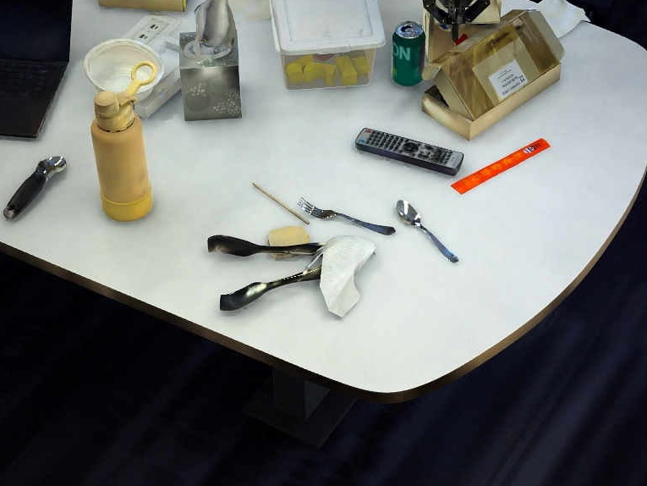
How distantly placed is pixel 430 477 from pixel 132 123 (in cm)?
109.7

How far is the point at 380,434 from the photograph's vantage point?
331.8 cm

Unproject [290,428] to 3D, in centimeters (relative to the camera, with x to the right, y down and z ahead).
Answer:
(-7.2, 40.3, 332.0)

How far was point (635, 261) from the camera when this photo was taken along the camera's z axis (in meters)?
3.678

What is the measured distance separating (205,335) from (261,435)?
81.2cm

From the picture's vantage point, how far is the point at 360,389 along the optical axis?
8.011ft

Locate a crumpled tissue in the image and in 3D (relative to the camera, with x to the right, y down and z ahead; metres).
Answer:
[340,271], at (0.029, 0.048, 2.579)

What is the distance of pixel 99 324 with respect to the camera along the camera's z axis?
11.680 ft

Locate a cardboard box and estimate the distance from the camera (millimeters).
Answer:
[495, 52], 2884 millimeters

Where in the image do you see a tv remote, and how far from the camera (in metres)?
(431, 157), 2.795 metres

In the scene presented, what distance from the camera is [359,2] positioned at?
2.969 m

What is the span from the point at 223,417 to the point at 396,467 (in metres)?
0.401

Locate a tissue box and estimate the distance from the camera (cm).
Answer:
[212, 94], 287.3 cm

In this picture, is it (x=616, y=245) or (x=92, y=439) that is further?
(x=616, y=245)

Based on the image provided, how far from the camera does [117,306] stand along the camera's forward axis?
3599 mm

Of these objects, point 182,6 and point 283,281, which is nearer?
point 283,281

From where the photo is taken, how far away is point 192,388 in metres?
3.419

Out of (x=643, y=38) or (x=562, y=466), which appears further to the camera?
(x=643, y=38)

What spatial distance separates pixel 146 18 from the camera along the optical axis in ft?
10.338

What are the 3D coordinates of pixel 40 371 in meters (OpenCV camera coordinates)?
(-0.645, 0.292, 3.462)

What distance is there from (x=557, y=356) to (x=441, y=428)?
341mm

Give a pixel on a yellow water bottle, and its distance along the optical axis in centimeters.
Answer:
(116, 179), 264.9 centimeters
